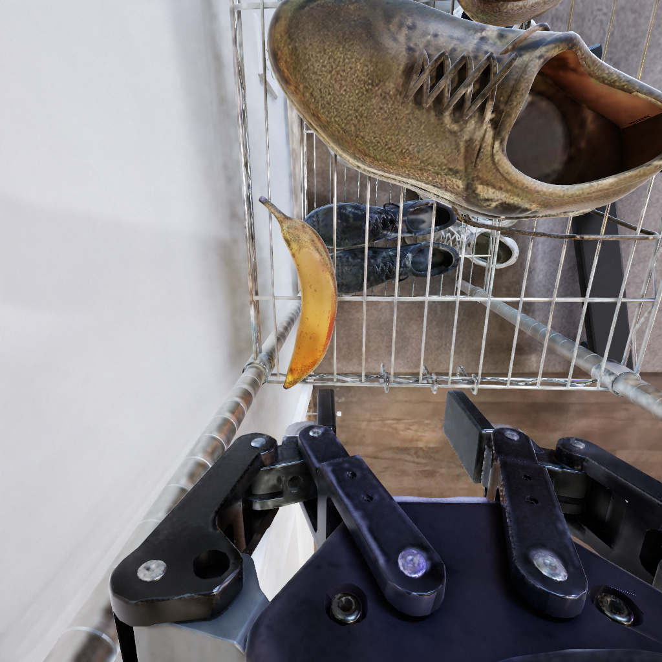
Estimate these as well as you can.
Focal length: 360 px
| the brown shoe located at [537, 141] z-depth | 10.6 inches |
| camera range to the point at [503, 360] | 38.1 inches |
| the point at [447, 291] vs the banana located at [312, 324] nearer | the banana located at [312, 324] |
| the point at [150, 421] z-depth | 9.9 inches |
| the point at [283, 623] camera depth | 2.4 inches |
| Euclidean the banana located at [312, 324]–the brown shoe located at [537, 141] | 9.0 inches |
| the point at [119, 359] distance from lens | 8.6 inches |
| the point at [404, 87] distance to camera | 9.1 inches |
